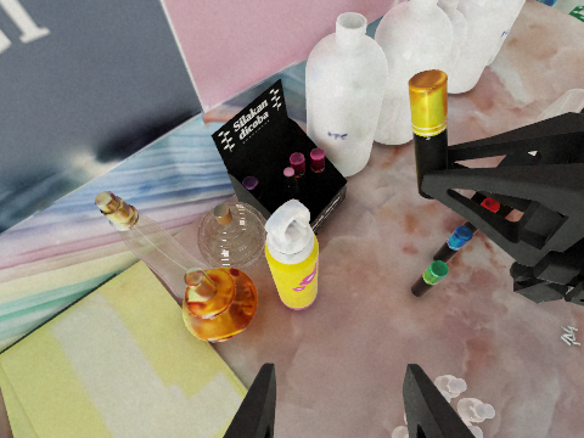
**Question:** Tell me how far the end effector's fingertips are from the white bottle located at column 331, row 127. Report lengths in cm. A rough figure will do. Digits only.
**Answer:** 34

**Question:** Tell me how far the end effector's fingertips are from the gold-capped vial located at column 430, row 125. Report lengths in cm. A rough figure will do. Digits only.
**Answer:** 13

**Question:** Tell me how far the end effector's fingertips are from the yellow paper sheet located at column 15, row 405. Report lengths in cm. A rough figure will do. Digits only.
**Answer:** 43

